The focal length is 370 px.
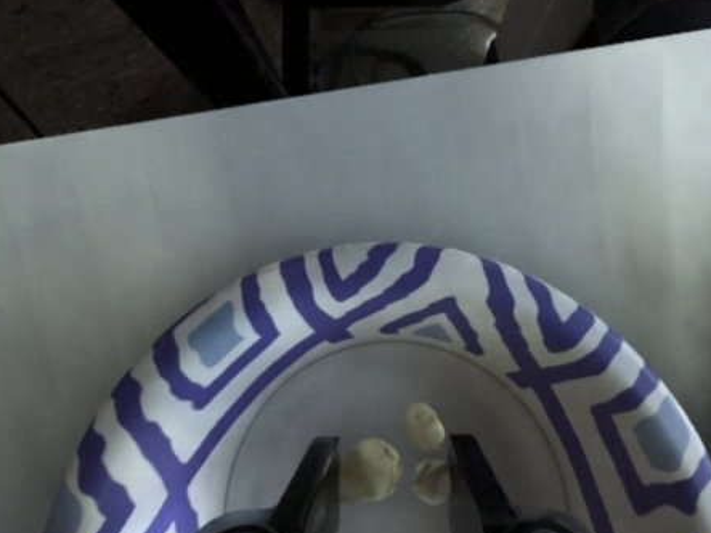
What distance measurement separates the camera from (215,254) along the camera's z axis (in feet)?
0.417

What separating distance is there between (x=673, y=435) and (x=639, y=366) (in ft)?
0.049

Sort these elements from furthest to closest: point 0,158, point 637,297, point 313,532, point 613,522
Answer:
point 0,158
point 637,297
point 613,522
point 313,532

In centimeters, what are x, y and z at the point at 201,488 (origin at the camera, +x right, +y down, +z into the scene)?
(-4.1, 6.1, 10.9)

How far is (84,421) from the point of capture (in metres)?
0.127

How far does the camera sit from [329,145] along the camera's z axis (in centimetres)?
12.6

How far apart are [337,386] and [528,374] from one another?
56 mm

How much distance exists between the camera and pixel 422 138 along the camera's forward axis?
0.122m

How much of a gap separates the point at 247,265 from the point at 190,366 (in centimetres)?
4.4

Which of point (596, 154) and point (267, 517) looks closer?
point (267, 517)

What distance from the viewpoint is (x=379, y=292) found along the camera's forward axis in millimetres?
86

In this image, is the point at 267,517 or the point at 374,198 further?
the point at 374,198

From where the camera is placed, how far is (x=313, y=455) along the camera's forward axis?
0.084 meters

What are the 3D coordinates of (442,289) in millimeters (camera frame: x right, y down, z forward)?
(20, 5, 82)

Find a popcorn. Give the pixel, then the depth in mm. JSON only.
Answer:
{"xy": [369, 472], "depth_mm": 86}

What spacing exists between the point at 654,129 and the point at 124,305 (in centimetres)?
18.6

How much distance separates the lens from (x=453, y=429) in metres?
0.112

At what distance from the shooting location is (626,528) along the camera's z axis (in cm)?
8.6
